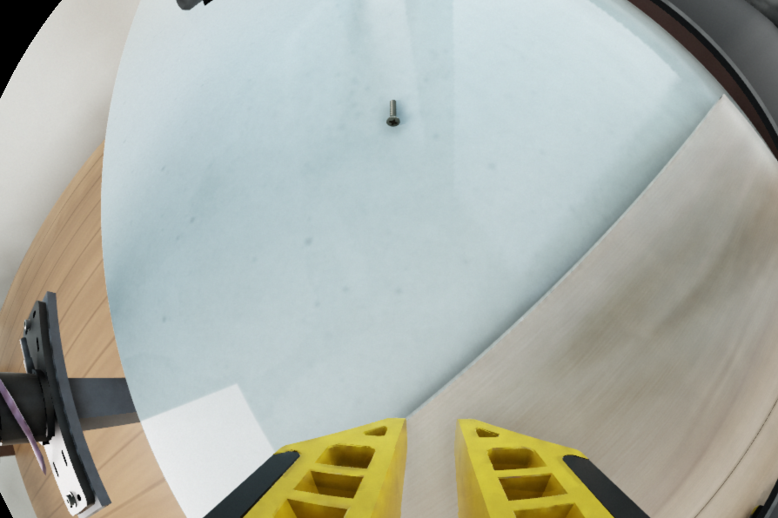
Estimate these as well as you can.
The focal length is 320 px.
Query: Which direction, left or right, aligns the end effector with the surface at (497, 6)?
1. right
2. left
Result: 1.
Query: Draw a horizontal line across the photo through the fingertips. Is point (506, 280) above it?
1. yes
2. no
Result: 1.
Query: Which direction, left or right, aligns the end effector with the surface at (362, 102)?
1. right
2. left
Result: 2.
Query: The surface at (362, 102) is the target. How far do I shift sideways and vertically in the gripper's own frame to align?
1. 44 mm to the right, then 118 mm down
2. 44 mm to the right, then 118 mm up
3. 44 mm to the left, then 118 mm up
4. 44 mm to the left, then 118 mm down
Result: 3.
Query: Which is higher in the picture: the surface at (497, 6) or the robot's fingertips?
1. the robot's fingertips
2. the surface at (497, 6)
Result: 2.
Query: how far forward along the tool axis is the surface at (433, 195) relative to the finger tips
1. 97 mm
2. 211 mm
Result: 1.
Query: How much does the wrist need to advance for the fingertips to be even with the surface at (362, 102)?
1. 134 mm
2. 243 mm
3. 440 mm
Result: 1.
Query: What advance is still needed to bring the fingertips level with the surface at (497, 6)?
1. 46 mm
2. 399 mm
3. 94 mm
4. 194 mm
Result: 4.
